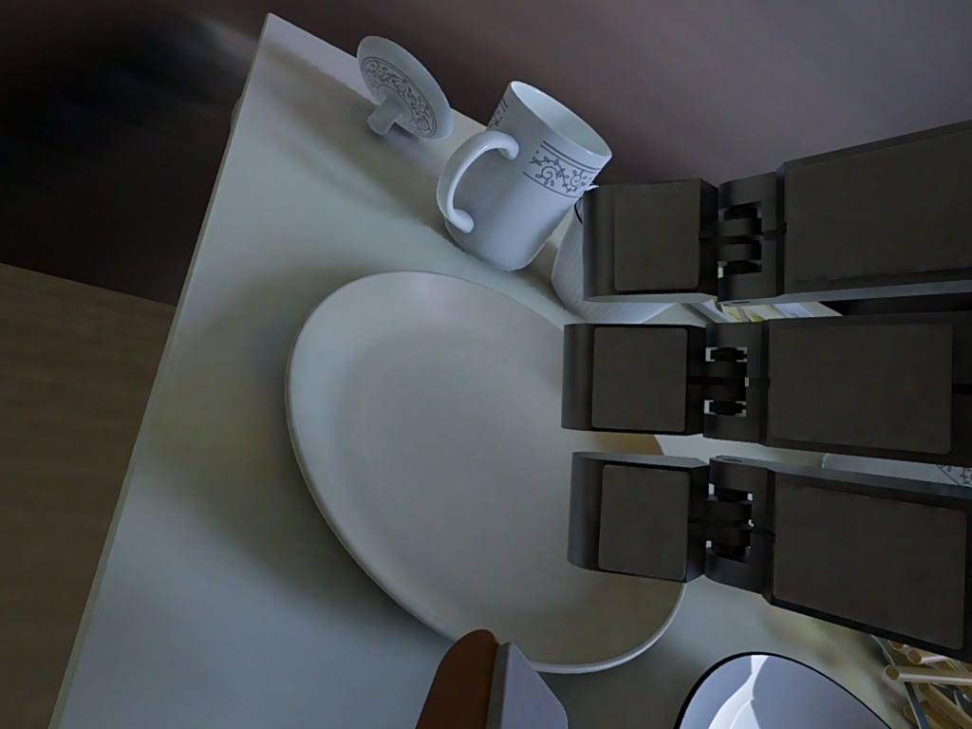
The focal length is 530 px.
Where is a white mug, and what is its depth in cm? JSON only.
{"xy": [507, 169], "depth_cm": 33.4}
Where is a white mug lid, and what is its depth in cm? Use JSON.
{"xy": [415, 96], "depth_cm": 40.3}
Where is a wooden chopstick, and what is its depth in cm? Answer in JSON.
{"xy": [938, 677], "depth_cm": 28.0}
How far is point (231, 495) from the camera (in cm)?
17.5
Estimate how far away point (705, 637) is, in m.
0.245
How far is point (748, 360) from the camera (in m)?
0.136
